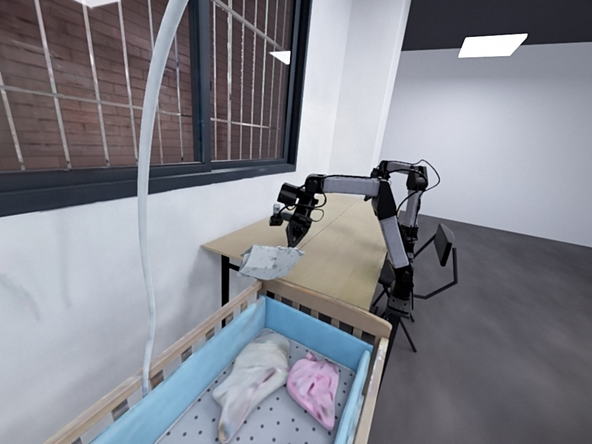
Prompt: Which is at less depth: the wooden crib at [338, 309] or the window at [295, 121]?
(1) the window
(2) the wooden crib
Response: (2) the wooden crib

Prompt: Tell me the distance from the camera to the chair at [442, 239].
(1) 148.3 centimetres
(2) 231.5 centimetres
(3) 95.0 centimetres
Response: (1) 148.3 centimetres

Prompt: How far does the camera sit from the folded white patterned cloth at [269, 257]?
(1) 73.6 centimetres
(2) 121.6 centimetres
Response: (1) 73.6 centimetres

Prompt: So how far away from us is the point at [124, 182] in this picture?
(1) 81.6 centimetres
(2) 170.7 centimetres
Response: (1) 81.6 centimetres

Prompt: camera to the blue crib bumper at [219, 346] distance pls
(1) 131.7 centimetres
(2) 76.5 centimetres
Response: (2) 76.5 centimetres

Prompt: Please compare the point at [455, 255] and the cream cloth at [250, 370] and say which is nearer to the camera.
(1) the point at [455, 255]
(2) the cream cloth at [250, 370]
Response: (2) the cream cloth at [250, 370]

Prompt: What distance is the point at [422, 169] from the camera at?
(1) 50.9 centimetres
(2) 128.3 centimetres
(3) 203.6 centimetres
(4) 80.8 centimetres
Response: (2) 128.3 centimetres

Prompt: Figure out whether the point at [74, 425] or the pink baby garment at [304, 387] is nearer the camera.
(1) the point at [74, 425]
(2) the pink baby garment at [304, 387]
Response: (1) the point at [74, 425]

